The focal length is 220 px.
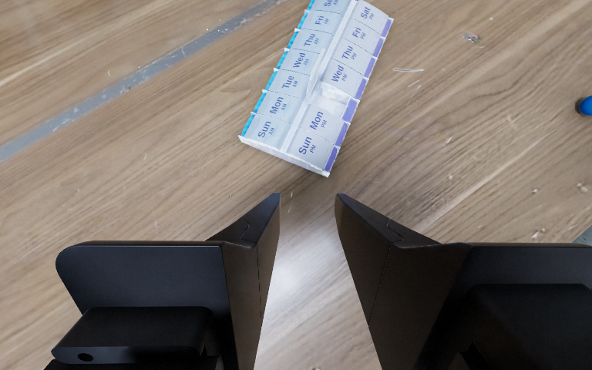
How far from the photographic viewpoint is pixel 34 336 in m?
0.22

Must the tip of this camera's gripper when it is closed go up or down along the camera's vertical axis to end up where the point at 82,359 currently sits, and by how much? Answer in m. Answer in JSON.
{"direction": "down", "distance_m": 0.020}

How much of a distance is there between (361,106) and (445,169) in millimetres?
124

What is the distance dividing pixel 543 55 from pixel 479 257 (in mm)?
424

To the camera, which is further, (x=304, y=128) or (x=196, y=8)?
(x=196, y=8)

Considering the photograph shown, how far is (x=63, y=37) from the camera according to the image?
11.70 inches

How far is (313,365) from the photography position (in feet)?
0.69

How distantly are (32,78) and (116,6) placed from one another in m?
0.15

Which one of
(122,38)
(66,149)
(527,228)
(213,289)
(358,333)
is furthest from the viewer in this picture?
(122,38)

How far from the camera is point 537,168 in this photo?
0.25 meters

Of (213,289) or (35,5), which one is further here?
(35,5)

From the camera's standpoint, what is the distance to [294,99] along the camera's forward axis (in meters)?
0.24

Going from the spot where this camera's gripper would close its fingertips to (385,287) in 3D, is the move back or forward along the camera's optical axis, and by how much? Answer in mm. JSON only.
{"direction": "back", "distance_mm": 48}

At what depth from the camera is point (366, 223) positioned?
0.07 m

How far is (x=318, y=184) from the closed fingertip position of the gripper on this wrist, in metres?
0.14

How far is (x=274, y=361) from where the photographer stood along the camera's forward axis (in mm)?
211

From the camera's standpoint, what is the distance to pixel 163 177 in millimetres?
252

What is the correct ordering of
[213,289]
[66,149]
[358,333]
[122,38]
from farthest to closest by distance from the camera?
[122,38] > [66,149] > [358,333] > [213,289]

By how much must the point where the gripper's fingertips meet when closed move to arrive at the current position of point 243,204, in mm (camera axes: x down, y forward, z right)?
(13, 132, -65)

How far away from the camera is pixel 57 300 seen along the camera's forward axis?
0.23m

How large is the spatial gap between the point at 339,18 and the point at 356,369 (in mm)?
388

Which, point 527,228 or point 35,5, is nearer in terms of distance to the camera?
point 527,228

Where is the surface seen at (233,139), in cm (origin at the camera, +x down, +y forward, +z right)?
(-5.6, 26.2, -7.7)

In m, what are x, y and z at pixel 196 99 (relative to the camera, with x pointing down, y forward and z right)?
(-0.110, 0.274, -0.126)

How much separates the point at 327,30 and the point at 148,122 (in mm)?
249

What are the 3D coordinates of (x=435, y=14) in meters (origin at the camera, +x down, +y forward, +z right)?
(-0.238, 0.299, 0.194)

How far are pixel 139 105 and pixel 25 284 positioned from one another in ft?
0.75
